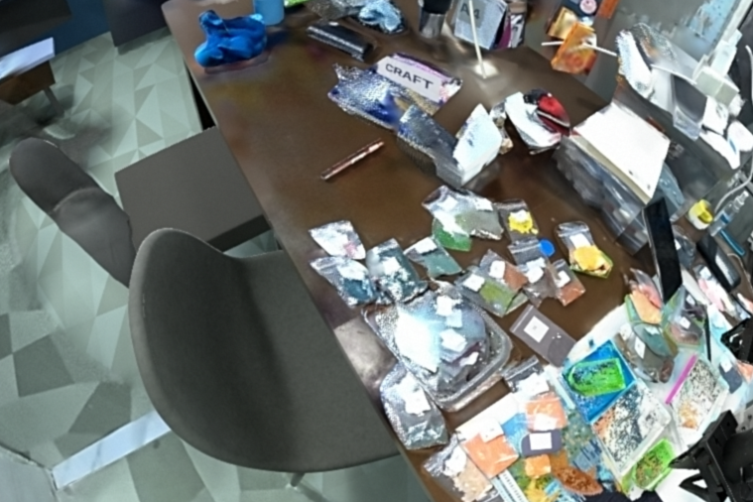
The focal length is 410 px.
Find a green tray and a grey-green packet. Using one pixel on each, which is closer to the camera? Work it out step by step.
Green tray: pixel (660, 458), depth: about 40.6 cm
Grey-green packet: pixel (486, 220), depth: about 59.5 cm
Comparison: 40.6 < 59.5
Answer: green tray
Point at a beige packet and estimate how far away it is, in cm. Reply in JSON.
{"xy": [461, 478], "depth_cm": 39.9}
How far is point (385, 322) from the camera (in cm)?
48.7
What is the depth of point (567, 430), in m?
0.43
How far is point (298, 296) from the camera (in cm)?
83.5
